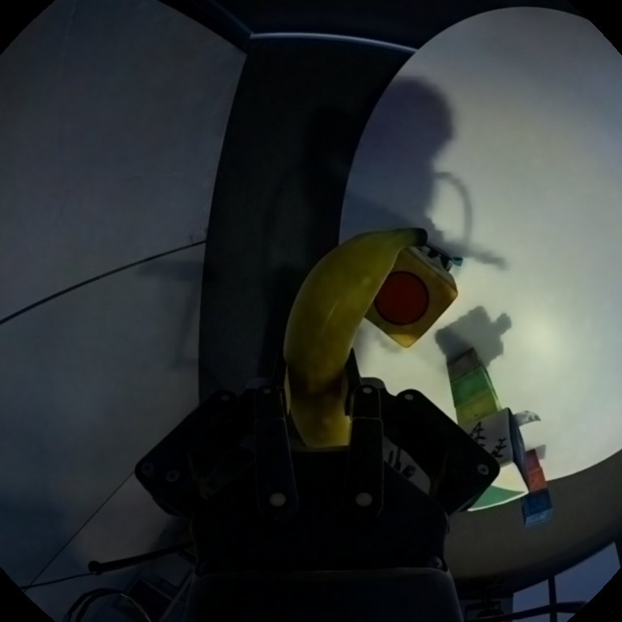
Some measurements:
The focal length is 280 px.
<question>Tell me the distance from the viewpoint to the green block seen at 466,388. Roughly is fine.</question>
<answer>Roughly 0.33 m</answer>
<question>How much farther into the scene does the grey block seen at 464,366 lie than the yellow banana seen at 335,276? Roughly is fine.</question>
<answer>Roughly 0.25 m</answer>
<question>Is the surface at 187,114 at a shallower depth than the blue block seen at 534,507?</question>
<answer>Nope</answer>
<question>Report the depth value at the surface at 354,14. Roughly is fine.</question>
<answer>Roughly 0.57 m</answer>
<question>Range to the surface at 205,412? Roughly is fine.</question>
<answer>Roughly 0.11 m</answer>
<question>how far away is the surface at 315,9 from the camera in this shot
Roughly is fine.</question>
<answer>Roughly 0.57 m</answer>
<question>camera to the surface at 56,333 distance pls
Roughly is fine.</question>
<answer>Roughly 0.64 m</answer>
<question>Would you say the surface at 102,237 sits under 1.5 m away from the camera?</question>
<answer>Yep</answer>
